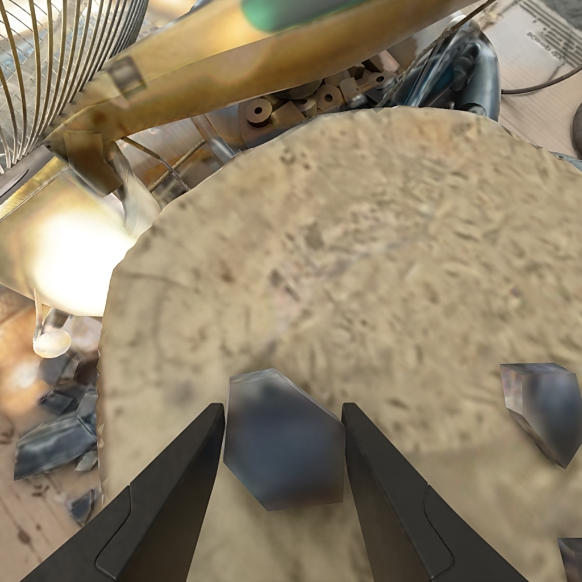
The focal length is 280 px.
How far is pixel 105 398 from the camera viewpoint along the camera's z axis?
4.97 inches

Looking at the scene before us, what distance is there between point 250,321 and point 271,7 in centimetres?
23.8

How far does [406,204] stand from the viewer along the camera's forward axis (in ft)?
0.510

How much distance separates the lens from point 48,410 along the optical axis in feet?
1.064

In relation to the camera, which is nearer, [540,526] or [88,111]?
[540,526]

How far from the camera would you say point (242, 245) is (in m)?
0.148

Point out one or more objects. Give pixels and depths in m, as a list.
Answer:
- dark polygonal chunk [298, 452]: 0.090 m

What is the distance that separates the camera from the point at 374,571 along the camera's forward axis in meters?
0.068

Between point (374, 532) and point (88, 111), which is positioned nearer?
point (374, 532)

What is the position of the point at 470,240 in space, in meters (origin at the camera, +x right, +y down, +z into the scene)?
(0.096, -0.027, 0.149)

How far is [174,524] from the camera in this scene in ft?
0.201

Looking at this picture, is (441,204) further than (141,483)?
Yes

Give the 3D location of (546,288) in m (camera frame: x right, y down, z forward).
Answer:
(0.129, -0.001, 0.141)

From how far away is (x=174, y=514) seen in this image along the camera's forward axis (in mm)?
61

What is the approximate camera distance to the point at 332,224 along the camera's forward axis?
152 mm

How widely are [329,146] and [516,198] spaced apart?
0.110 meters

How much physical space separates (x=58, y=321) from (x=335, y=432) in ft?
0.969

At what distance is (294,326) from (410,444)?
72mm
